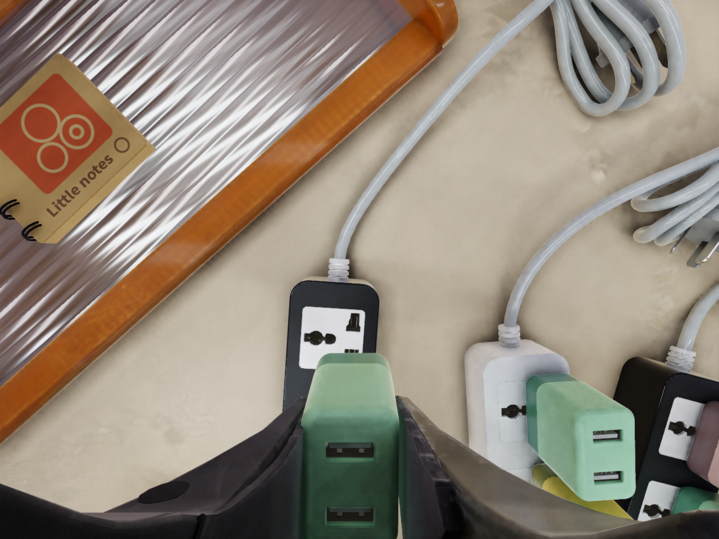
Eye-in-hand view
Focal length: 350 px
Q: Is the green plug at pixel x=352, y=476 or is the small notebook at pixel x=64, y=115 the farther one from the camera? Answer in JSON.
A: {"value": "small notebook"}
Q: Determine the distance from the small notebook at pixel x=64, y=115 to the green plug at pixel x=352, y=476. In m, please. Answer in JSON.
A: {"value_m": 0.217}
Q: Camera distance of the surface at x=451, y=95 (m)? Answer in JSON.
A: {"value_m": 0.188}
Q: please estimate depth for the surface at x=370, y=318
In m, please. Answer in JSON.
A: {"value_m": 0.191}
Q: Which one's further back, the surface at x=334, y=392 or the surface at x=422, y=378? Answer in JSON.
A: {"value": "surface at x=422, y=378"}
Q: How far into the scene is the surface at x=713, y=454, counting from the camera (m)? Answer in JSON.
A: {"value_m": 0.184}
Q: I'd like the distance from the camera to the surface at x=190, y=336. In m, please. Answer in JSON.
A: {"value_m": 0.219}
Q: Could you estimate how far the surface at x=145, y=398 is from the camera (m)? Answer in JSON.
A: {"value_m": 0.220}
